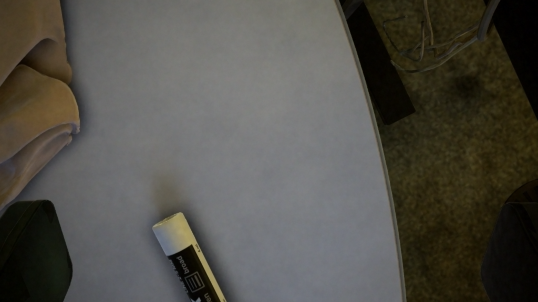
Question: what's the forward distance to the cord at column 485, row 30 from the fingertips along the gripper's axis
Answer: 0.155 meters

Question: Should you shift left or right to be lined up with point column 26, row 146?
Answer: left

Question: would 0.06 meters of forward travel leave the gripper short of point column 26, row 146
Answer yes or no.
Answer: yes

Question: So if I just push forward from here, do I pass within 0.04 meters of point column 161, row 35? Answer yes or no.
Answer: no

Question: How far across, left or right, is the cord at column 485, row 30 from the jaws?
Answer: right 0.110 meters

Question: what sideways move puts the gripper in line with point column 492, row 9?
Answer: right 0.109 meters

